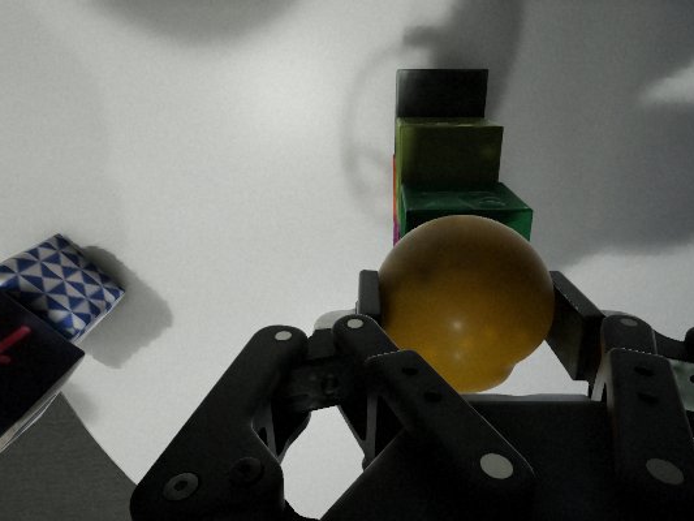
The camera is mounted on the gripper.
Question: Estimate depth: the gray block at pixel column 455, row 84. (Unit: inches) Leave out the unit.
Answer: 10.9

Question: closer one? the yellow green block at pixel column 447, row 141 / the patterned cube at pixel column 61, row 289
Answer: yellow green block

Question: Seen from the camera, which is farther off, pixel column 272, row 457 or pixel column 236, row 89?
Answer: pixel column 236, row 89

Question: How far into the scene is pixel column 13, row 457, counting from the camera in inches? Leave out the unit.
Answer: 60.1

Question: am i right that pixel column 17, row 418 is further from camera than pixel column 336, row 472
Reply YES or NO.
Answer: NO.

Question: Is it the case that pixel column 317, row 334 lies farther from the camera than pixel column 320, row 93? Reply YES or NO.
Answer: NO.

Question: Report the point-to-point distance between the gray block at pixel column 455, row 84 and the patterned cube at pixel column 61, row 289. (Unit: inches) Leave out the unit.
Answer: 12.8

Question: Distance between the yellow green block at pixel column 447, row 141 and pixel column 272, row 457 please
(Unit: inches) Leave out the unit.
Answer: 7.8

